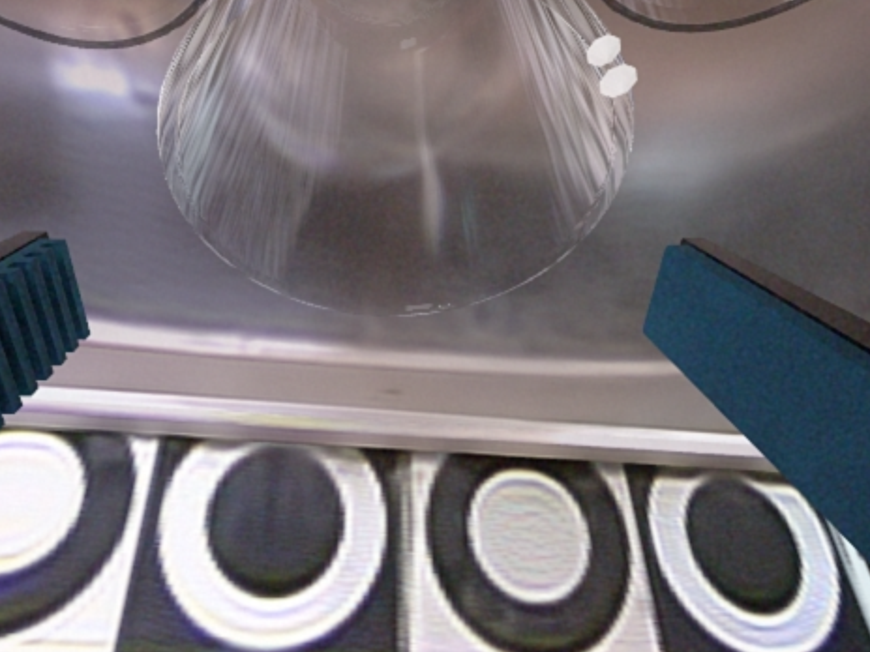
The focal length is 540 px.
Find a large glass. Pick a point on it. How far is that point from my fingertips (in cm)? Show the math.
Where the fingertips would meet: at (369, 286), depth ≈ 8.7 cm
Large glass: at (465, 40), depth ≈ 13.4 cm
Ahead = object depth - fingertip depth = 13.4 - 8.7 = 4.7 cm
Right of the fingertips ≈ 2.3 cm
Down from the fingertips ≈ -6.6 cm
Distance = √(ahead² + right² + down²) = √(4.7² + 2.3² + (-6.6)²) = 8.4 cm
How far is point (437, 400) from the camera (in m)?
0.199
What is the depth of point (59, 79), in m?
0.162
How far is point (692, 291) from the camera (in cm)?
7.8
